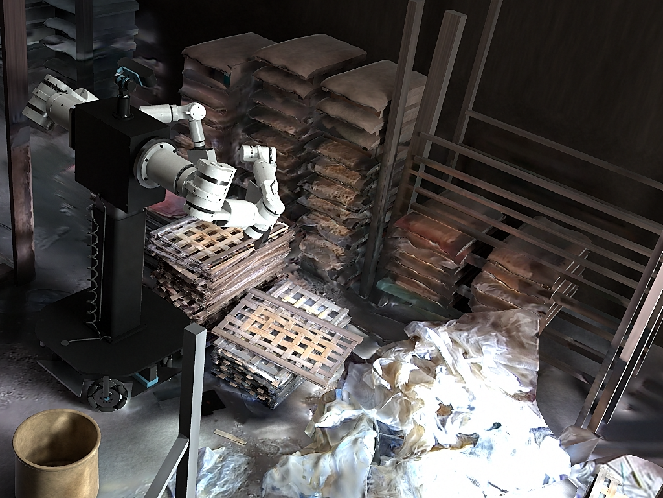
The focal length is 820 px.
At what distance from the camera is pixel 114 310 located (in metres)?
3.017

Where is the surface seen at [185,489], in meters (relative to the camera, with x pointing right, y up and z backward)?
(-0.344, -0.566, -1.926)

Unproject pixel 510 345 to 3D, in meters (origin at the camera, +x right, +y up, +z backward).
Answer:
(0.737, -0.396, -3.371)

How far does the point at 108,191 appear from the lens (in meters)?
2.760

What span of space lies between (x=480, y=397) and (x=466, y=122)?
4.473ft

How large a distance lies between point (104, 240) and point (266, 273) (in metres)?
0.981

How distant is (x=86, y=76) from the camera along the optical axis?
4983mm

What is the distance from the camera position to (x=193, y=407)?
5.938 ft

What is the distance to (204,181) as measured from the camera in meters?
2.516

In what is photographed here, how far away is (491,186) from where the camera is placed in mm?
3431

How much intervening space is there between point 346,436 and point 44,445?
1.086m

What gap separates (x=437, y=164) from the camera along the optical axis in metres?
3.535

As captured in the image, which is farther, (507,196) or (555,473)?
(507,196)

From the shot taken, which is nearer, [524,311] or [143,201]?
[143,201]

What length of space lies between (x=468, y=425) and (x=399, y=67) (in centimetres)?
149.9

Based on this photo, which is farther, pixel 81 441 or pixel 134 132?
pixel 81 441

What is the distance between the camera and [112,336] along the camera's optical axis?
3077mm
